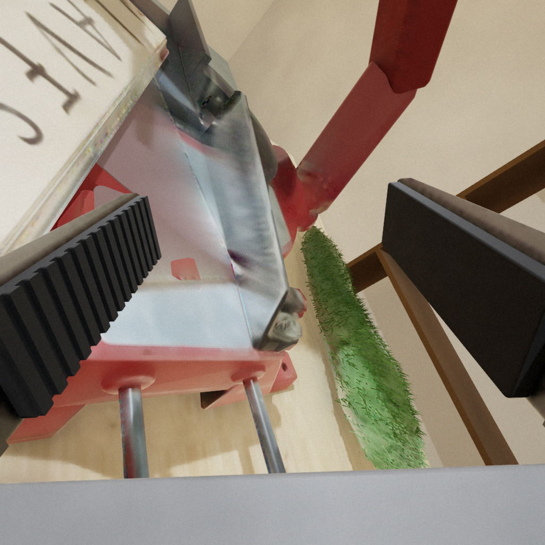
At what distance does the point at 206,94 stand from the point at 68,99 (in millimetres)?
178

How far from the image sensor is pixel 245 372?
0.20m

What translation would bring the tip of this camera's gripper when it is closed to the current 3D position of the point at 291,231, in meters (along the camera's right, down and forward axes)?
(0.020, -0.018, 0.202)

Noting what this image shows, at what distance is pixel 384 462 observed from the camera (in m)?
0.29

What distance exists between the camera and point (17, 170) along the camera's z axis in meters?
0.12

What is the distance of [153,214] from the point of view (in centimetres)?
18.3

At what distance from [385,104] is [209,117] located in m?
0.19

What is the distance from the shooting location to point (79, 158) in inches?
5.79

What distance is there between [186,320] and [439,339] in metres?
1.63

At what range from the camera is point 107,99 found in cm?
17.9

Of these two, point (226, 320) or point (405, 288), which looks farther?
point (405, 288)

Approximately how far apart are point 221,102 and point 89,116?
0.588 feet

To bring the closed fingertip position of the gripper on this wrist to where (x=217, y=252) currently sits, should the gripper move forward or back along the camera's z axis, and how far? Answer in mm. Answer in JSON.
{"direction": "forward", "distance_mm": 99}

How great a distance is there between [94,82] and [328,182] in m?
0.26

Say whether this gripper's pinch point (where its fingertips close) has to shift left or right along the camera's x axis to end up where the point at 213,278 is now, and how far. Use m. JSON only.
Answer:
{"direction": "left", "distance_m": 0.035}

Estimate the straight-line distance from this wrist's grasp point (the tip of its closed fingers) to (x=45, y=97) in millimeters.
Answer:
123

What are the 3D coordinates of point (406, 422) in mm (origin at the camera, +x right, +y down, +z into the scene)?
(132, 148, 314)

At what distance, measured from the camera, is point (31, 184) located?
11.9cm

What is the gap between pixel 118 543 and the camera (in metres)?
0.02

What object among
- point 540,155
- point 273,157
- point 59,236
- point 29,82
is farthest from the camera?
point 540,155

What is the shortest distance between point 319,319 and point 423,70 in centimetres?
29.2

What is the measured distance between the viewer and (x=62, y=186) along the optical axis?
0.14 metres

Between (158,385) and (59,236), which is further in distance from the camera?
(158,385)

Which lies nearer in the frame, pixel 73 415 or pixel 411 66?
pixel 73 415

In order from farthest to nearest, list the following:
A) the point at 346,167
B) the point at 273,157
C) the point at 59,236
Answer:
the point at 346,167
the point at 273,157
the point at 59,236

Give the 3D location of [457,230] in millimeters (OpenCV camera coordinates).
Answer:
(35, -8, 60)

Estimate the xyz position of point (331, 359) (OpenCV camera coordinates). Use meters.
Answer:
(0.070, 0.104, 0.381)
